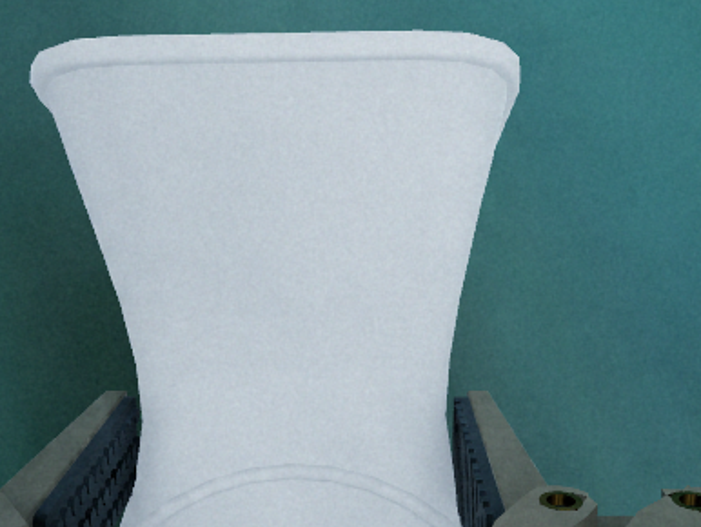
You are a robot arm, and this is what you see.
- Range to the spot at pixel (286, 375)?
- I'd say 182 mm.
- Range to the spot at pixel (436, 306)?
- I'd say 180 mm.
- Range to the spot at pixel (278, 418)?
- I'd say 183 mm.
